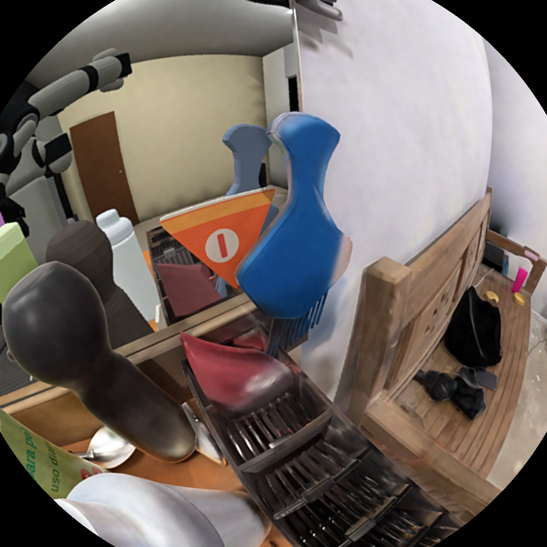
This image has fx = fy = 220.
Prompt: Tell me the distance from the viewpoint to point <413, 322>.
Response: 13.7 inches

Prompt: Give me the range from the camera to point <286, 65>.
Response: 3.5 inches

Prompt: If I'm looking through this camera, how far away is the blue plastic comb located at <283, 260>?
Response: 4.3 inches

Prompt: what is distance of point <95, 209> to the camera
Response: 3.1 inches

Prompt: I need to know which of point <232, 352> and point <365, 166> is farther from the camera.
Response: Point <365, 166>

Prompt: Looking at this photo, what's the depth of point <270, 105>?
Response: 4.0 inches

Prompt: So how far away from us is point <163, 286> in this picture?
Response: 4.7 inches

Prompt: Point <270, 105> is how far from the blue plastic comb located at <283, 260>?
Response: 3.6 inches

